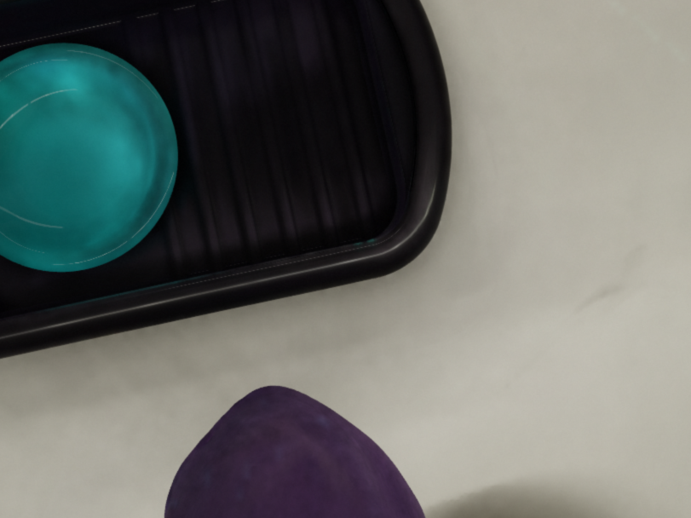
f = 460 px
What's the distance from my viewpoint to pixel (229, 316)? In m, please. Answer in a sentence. Looking through the camera, pixel (229, 316) is about 0.21 metres away.
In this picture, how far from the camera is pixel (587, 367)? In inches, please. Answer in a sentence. The range from the camera to pixel (587, 367) is 9 inches.
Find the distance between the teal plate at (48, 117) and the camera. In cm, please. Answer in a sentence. The distance between the lens and the teal plate at (48, 117) is 20 centimetres.
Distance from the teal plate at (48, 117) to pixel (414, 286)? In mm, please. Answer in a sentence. In the real scene, pixel (414, 286) and the teal plate at (48, 117) are separated by 183 millimetres, point to point.
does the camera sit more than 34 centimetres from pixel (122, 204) No
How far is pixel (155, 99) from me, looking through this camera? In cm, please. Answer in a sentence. In camera coordinates, pixel (155, 99) has a depth of 19 centimetres.
